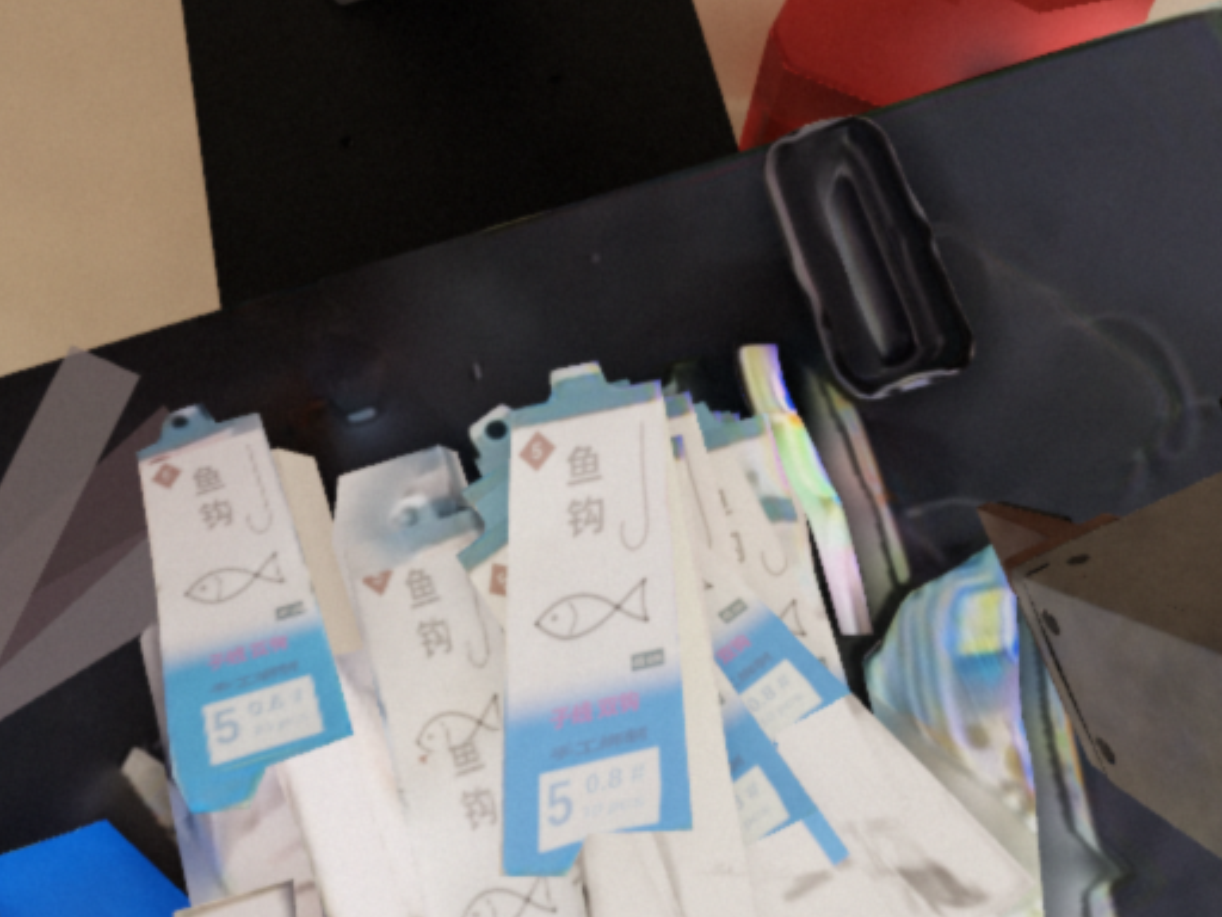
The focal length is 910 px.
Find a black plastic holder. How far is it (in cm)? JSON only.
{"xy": [920, 330], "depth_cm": 35.1}
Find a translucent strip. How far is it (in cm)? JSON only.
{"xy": [56, 650], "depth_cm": 38.0}
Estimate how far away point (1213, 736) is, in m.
0.14
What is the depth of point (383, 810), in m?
0.32
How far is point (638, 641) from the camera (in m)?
0.28
